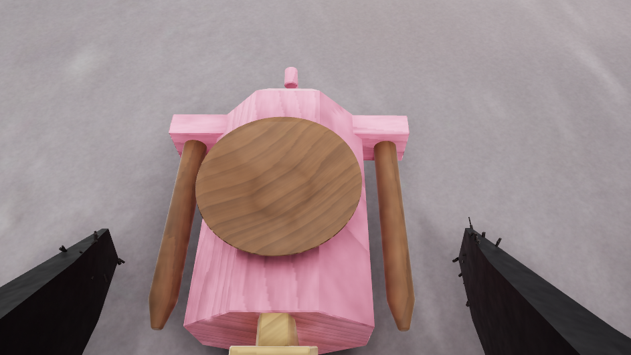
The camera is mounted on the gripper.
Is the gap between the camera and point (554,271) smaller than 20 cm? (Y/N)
Y
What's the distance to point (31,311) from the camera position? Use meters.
The camera is 0.078 m from point (31,311).
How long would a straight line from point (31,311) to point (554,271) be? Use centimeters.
They're about 14.9 cm apart.
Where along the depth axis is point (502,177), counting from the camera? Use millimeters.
That's 163 mm.
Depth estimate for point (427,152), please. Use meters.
Around 0.170 m.
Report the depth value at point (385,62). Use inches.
Around 7.9 in.
